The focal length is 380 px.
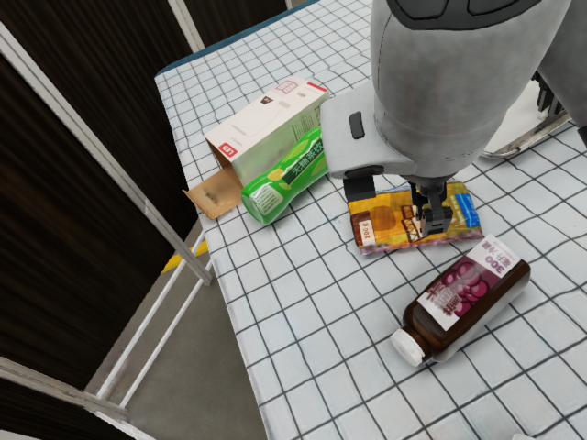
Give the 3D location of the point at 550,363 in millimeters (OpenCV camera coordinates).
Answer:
(255, 142, 381)

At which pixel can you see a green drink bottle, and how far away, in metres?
(261, 198), 0.553 metres

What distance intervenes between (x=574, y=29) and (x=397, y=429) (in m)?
0.359

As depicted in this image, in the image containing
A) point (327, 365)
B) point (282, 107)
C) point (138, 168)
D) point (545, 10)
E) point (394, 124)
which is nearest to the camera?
point (545, 10)

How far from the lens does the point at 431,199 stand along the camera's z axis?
36.1 centimetres

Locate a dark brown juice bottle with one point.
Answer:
(435, 321)

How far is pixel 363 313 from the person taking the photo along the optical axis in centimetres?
46.5

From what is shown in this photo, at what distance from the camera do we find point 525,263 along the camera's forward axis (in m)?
0.403

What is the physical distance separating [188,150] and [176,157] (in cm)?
51.6

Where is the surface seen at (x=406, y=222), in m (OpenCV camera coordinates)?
(0.149, 0.003, 0.506)

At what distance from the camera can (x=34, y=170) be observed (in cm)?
85.8

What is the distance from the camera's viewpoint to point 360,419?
0.395m

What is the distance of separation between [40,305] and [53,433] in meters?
0.455

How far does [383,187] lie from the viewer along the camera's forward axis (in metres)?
0.579

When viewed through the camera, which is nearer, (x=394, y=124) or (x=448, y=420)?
(x=394, y=124)

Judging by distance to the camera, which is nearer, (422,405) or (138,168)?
(422,405)

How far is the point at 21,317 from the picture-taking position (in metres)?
0.902

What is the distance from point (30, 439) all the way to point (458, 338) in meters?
0.487

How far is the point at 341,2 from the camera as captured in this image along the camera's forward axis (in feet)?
3.306
